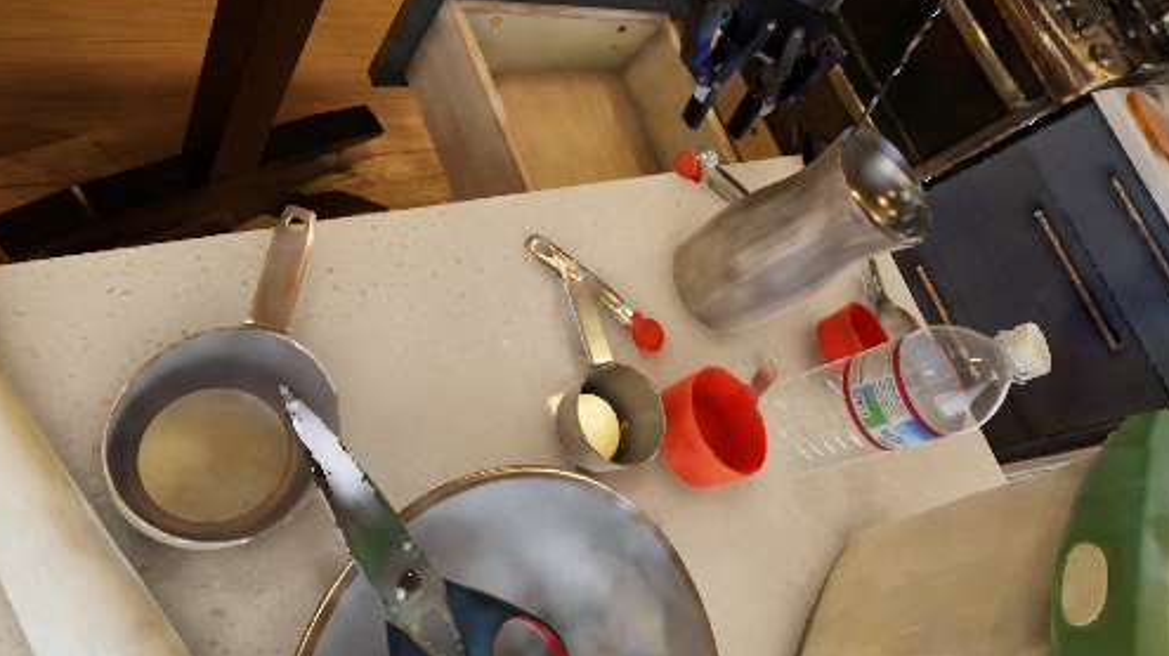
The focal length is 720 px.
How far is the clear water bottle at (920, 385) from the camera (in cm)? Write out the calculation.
Real size ≈ 15.0 cm
Opposite edges: (765, 427), (1005, 363)
Apparent size = sqrt((1005 - 765)^2 + (427 - 363)^2) = 248 px
Depth = focal length * real size / apparent size = 720 * 15.0 / 248 = 43.5 cm
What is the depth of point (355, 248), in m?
0.40
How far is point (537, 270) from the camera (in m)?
0.46
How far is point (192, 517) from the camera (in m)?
0.31
